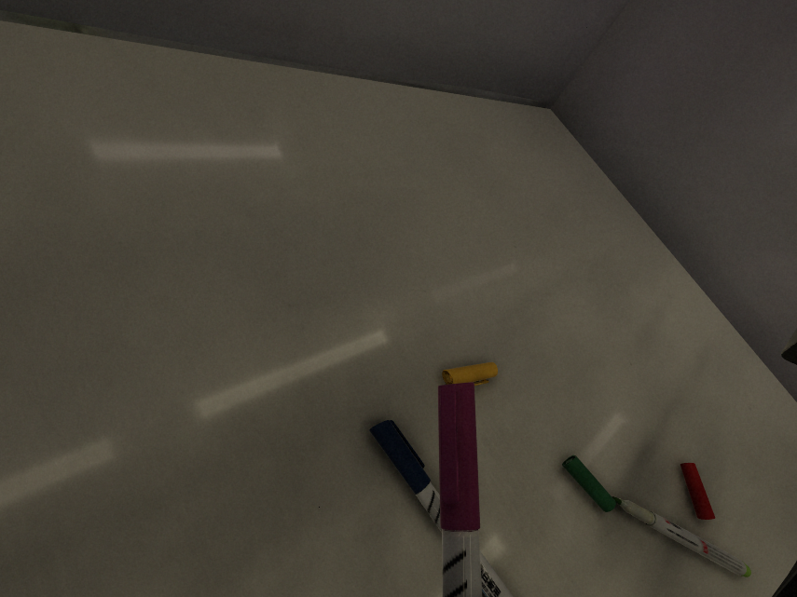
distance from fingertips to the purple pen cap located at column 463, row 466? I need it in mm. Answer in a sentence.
The distance separating the purple pen cap located at column 463, row 466 from the fingertips is 29 millimetres.

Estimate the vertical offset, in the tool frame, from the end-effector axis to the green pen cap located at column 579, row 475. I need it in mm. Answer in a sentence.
In the gripper's frame, the vertical correction needed to align with the green pen cap located at column 579, row 475 is 72 millimetres down.

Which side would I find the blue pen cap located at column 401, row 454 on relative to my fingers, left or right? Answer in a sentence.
The blue pen cap located at column 401, row 454 is positioned to the gripper's left.

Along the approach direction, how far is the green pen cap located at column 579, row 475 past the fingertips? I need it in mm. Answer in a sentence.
Along the tool axis, the green pen cap located at column 579, row 475 sits beyond the tool tip by 130 millimetres.

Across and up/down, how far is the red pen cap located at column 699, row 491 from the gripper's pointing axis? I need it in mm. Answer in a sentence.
In the gripper frame, pointing the fingers straight at the red pen cap located at column 699, row 491 calls for a shift of 210 millimetres right and 117 millimetres down.

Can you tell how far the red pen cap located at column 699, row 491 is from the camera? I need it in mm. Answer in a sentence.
Relative to the camera, the red pen cap located at column 699, row 491 sits at a depth of 271 millimetres.

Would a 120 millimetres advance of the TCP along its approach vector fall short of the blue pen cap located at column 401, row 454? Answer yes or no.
no

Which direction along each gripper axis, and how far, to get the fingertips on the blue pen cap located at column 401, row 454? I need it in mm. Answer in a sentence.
The hand-frame displacement from the fingertips to the blue pen cap located at column 401, row 454 is 24 millimetres left, 27 millimetres down and 91 millimetres forward.

